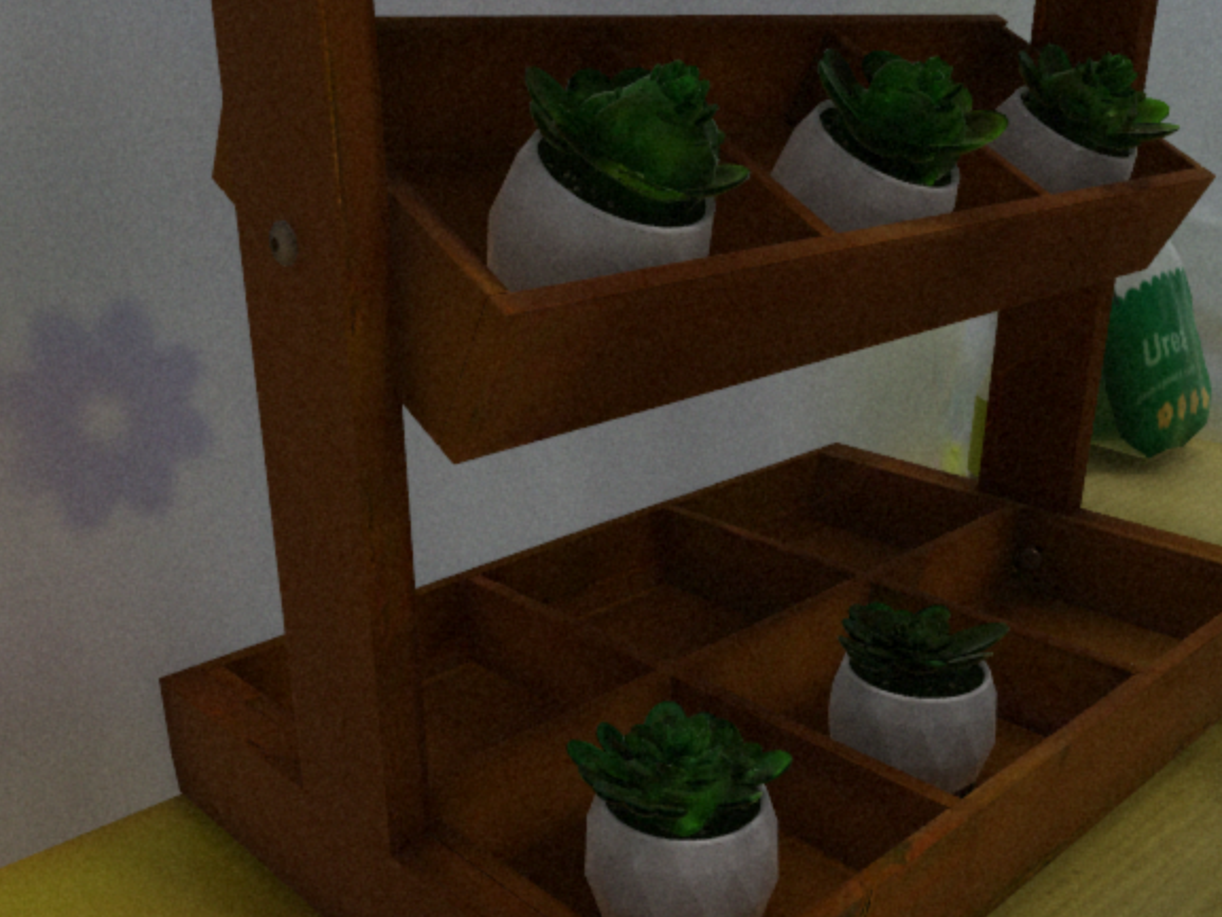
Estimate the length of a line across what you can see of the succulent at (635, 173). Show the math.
Physical size ≈ 6.4 cm
Endpoints: (506, 179), (747, 169)
Size in pixels = √((747 − 506)² + (179 − 169)²) = 241 px
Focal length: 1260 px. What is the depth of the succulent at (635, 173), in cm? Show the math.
Distance from the camera = focal length × physical size ÷ size in pixels = 1260 × 6.4 ÷ 241 = 33.5 cm
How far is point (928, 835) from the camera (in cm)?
37.4
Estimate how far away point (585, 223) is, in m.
0.318
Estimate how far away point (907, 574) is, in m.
0.566
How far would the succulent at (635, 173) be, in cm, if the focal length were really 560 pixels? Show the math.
Distance from the camera = focal length × physical size ÷ size in pixels = 560 × 6.4 ÷ 241 = 14.9 cm
